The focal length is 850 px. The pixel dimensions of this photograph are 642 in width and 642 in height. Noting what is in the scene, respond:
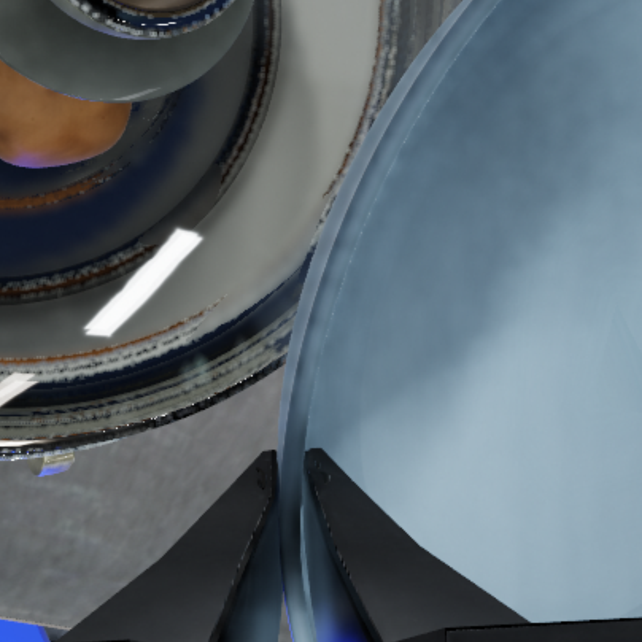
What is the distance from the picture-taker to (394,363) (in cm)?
14.8

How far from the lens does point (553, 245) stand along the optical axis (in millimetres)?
158

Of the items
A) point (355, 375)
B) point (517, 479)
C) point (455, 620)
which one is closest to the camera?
point (455, 620)

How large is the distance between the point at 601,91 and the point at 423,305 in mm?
52

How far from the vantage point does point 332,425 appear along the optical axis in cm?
14.4

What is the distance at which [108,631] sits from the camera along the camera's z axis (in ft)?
0.276

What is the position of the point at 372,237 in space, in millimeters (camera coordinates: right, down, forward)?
(8, -14, 136)

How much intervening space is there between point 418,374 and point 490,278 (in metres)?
0.022

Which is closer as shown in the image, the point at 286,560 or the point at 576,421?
the point at 286,560

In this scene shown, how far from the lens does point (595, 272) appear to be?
0.544ft

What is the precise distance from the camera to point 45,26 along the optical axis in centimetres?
16.6

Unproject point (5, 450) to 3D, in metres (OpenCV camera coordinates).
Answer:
(-0.076, 0.031, 0.209)

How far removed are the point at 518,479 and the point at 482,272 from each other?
1.88 inches

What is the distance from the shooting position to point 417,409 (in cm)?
15.4

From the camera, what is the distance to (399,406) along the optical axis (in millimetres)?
152

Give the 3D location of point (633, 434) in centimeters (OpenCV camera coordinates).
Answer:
(6.9, 2.5, 18.8)

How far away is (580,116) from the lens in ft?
0.496

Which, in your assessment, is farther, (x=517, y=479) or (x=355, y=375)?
(x=517, y=479)

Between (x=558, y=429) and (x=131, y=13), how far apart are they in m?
0.117

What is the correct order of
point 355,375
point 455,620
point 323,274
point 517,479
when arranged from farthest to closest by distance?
point 517,479, point 355,375, point 323,274, point 455,620

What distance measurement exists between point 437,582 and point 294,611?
1.49 inches

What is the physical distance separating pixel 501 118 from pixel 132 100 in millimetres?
82

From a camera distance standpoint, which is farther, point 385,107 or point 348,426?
point 348,426
